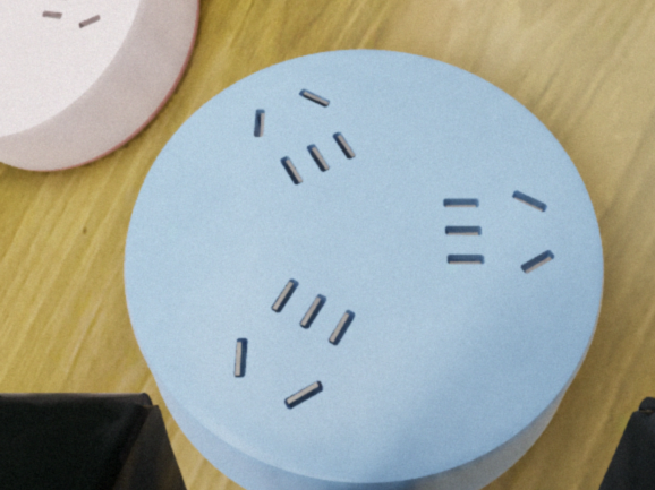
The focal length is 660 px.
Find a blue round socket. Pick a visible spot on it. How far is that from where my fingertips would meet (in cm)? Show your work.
Where the fingertips would meet: at (365, 489), depth ≈ 12.5 cm
Blue round socket: at (291, 228), depth ≈ 13.4 cm
Forward = object depth - fingertip depth = 13.4 - 12.5 = 0.9 cm
Right of the fingertips ≈ -1.5 cm
Down from the fingertips ≈ -4.9 cm
Total distance = √(forward² + right² + down²) = √(0.9² + (-1.5)² + (-4.9)²) = 5.2 cm
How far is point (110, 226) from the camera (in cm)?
21.7
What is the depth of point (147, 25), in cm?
20.0
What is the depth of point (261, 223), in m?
0.135
